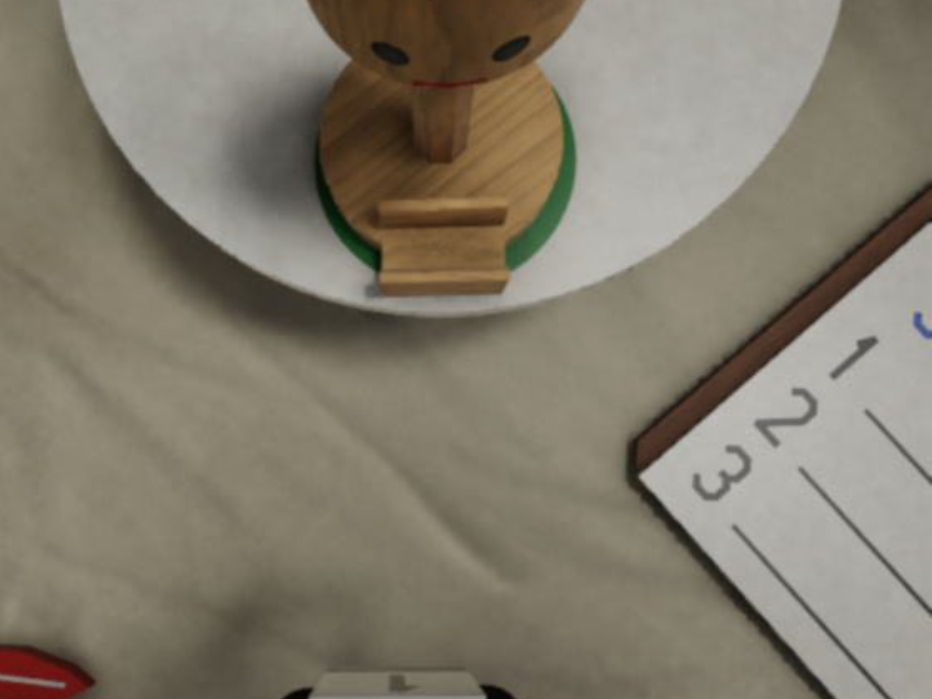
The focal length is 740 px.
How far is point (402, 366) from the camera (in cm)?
24.4
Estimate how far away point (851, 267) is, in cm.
23.2
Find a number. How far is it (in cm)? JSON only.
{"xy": [412, 693], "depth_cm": 10.8}
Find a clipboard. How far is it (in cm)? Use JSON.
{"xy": [822, 289], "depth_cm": 23.2}
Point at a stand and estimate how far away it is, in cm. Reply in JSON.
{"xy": [481, 147], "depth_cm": 15.6}
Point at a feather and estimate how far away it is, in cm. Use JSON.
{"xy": [17, 688], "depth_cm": 23.7}
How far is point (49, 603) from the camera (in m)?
0.245
